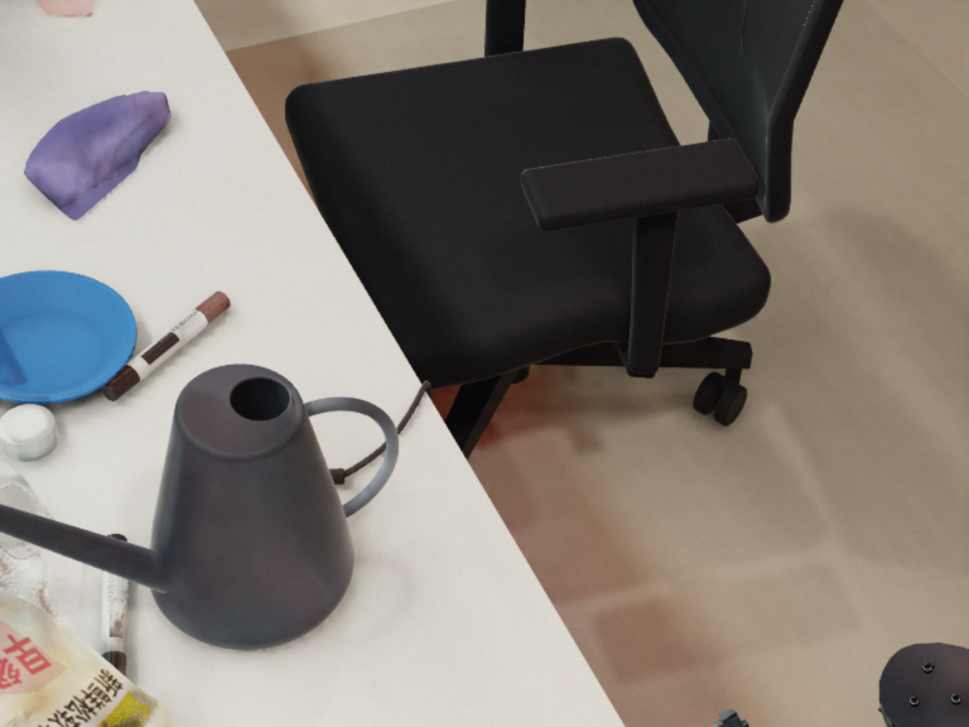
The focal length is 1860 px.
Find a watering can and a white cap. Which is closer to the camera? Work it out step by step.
Watering can: at (266, 533), depth ≈ 124.9 cm
White cap: at (35, 437), depth ≈ 141.9 cm
Compare the depths: 124.9 < 141.9
Closer: watering can
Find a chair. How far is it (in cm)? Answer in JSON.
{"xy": [481, 240], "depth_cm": 215.0}
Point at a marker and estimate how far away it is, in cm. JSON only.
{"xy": [208, 311], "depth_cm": 153.3}
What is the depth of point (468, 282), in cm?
210.8
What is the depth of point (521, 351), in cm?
207.4
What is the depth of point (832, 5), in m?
1.89
